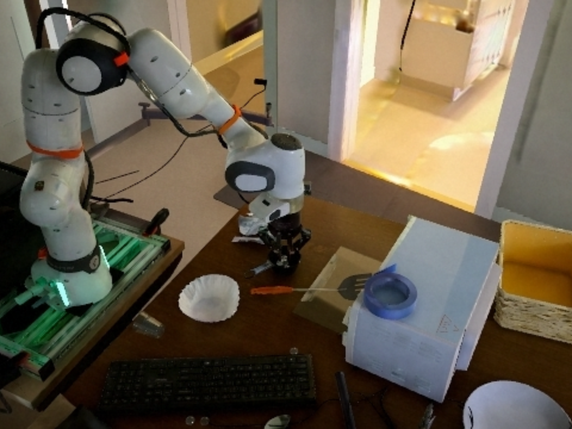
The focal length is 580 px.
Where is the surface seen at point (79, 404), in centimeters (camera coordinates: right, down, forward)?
(-41.9, 38.6, 118.5)

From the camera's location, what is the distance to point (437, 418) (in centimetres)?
120.0

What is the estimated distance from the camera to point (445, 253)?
51.36 inches

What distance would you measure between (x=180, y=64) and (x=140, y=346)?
2.137ft

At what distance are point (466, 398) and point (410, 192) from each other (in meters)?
1.962

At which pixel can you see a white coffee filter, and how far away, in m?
(217, 298), 1.465 m

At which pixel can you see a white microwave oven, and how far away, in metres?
(424, 368), 1.157 metres

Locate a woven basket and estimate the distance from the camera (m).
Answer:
(541,274), 1.533 m

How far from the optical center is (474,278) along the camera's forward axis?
1241 mm

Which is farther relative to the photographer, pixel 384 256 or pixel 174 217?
pixel 174 217

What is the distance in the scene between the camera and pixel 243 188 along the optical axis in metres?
1.273

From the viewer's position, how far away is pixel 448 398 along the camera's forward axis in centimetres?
121.2

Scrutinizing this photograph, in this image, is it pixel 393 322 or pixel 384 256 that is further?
pixel 384 256

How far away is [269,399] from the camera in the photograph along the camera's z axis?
1212 millimetres

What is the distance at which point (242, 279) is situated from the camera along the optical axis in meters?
1.526

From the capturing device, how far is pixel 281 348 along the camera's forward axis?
1346mm

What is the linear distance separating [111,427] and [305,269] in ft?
2.027

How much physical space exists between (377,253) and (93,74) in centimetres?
89.7

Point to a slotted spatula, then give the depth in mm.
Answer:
[349, 290], 1433 mm

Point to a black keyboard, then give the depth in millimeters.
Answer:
(279, 391), 1230 millimeters

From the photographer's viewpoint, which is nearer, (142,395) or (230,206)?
(142,395)

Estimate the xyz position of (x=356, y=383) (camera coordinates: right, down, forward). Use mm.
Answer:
(156, 371, 1270)
